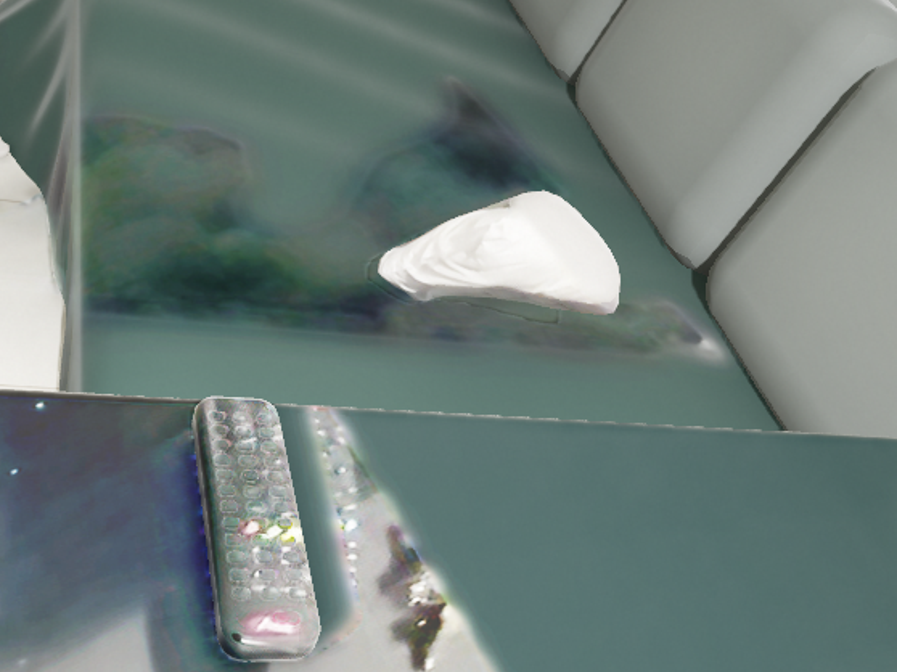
The estimated width of the remote control is 4.6 cm.
The image puts the remote control at a depth of 52.9 cm.
